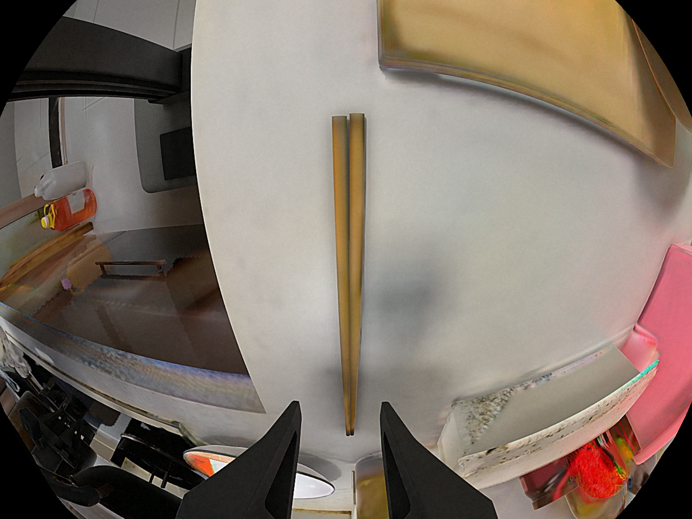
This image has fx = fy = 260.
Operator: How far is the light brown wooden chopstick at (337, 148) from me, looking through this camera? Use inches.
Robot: 3.9 inches
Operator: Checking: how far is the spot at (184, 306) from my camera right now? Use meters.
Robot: 0.391 meters
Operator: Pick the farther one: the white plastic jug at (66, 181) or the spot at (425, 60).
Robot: the white plastic jug at (66, 181)
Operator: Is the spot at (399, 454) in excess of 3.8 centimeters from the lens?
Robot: yes
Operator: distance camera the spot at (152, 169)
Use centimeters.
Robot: 62.7 centimeters
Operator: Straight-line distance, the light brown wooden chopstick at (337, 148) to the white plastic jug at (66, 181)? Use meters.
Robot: 1.446 meters
